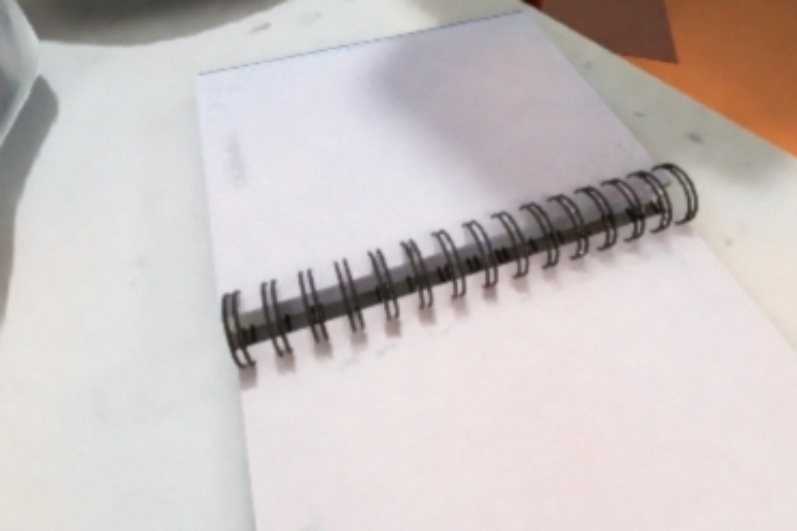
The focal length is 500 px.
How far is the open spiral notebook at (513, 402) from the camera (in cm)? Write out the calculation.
Physical size ≈ 19.5 cm
Opposite edges: (247, 454), (792, 349)
Apparent size = √((792 - 247)² + (454 - 349)²) = 555 px
Depth = focal length · physical size / apparent size = 500 · 19.5 / 555 = 17.6 cm
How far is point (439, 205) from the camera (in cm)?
21.3
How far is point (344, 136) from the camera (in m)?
0.238
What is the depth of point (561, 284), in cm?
20.1
